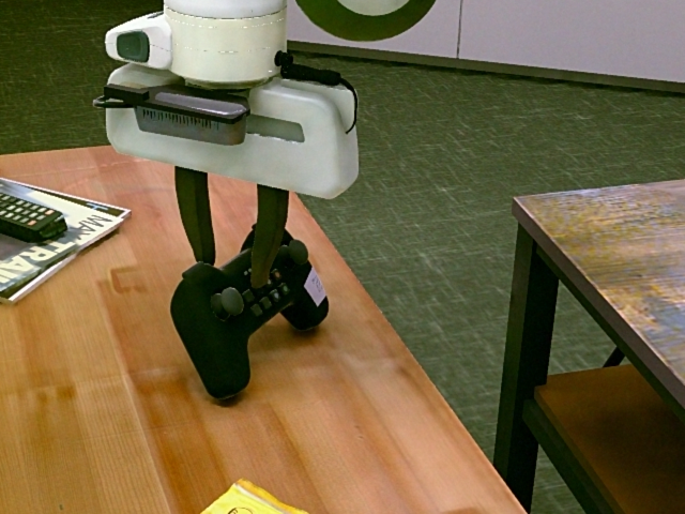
the black game controller located at (225, 291) depth (centimetres): 97
distance camera to the magazine located at (20, 292) (centimetres): 112
estimated depth of the black remote control located at (34, 225) (centimetres): 120
